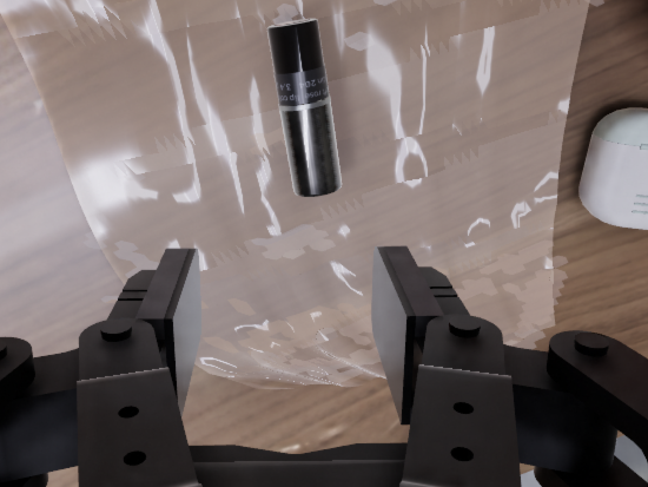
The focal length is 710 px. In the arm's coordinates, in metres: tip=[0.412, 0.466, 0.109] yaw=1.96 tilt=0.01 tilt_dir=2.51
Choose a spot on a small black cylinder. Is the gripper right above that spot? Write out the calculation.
Small black cylinder: pixel (305, 93)
Where the gripper would land: (279, 162)
Gap right in the picture ≈ 0.010 m
Gap up in the picture ≈ 0.029 m
Picture right, in the arm's axes = (cos(yaw), sin(yaw)) = (cos(1.96), sin(1.96)) = (-0.379, 0.925)
Picture up, in the arm's axes = (-sin(yaw), cos(yaw)) = (-0.925, -0.379)
Move = gap right × picture right + gap up × picture up = 0.010 × (-0.379, 0.925) + 0.029 × (-0.925, -0.379) = (-0.031, -0.002) m
Goal = tip + move = (0.412, 0.466) + (-0.031, -0.002) = (0.381, 0.464) m
Distance to move = √((-0.031)² + (-0.002)²) = 0.031 m
Lined up (within 0.02 m)? 0.031 ≥ 0.02, so no
